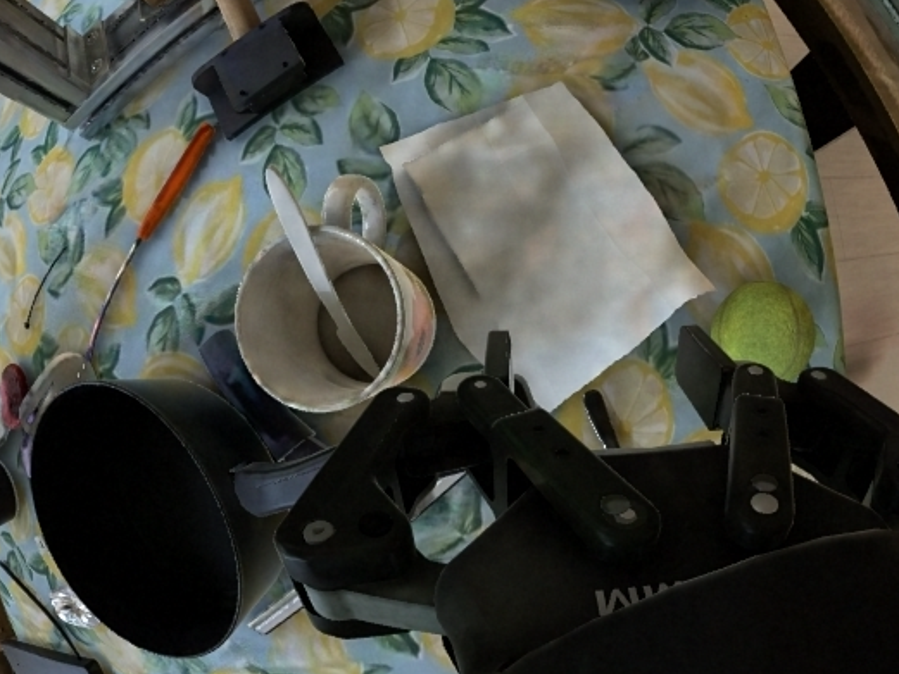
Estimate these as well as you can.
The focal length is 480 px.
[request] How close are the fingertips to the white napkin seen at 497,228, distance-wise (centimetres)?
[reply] 13.8cm.
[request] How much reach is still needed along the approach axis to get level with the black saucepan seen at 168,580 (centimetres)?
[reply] 3.1cm ahead.
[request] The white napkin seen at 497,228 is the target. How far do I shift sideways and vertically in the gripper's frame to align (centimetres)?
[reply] Go 3.6cm left and 1.9cm up.
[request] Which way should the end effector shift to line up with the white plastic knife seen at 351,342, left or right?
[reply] Easy: left.
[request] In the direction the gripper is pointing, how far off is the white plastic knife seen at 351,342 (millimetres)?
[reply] 79mm ahead.
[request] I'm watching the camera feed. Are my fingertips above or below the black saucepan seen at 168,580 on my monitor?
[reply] The fingertips appear above the black saucepan seen at 168,580 in the photo.
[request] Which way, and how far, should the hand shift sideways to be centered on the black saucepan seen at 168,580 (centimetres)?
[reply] Close to 29.9cm left.
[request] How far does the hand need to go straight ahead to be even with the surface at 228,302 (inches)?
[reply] 5.0in.
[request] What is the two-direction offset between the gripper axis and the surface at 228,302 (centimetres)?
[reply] The alignment correction needed for the surface at 228,302 in gripper coordinates is 22.4cm left and 2.7cm down.
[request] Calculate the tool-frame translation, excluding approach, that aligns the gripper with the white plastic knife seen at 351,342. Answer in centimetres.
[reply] It's 11.6cm left and 3.3cm down in the gripper's frame.
